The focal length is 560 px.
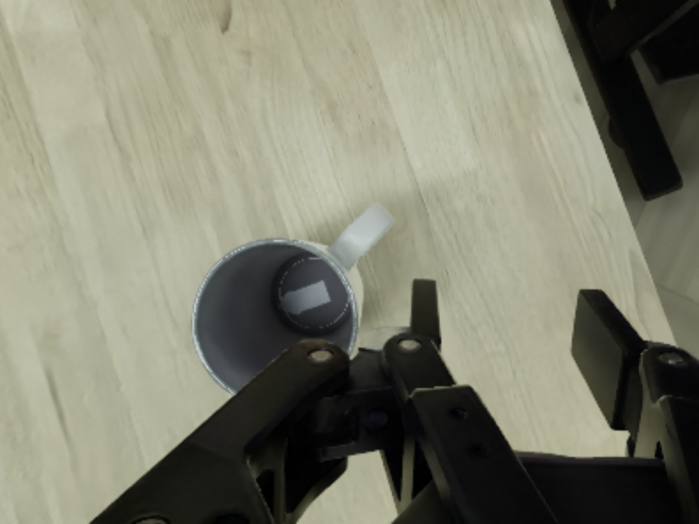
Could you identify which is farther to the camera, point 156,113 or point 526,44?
point 156,113

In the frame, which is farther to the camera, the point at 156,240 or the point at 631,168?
the point at 631,168

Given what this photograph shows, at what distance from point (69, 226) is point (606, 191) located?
397mm

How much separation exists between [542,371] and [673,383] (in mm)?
311

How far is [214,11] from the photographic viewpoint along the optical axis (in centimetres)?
41.2

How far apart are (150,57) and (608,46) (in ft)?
2.821

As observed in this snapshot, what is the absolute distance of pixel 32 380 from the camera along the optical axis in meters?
0.445

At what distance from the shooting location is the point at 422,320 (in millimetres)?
137

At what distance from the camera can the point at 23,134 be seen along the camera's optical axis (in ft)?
1.425

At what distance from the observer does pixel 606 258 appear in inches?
15.41

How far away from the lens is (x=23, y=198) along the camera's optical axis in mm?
437

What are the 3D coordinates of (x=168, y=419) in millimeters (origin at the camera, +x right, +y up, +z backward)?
(-129, -111, -436)

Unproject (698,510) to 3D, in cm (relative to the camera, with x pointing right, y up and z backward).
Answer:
(4.5, -3.2, -7.2)

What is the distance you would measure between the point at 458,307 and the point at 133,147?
0.268 m

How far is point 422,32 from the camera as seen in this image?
0.395 m

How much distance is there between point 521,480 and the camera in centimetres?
7.8

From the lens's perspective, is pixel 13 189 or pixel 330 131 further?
pixel 13 189

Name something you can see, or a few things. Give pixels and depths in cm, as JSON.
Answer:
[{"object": "white mug", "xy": [242, 300], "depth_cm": 35.6}]
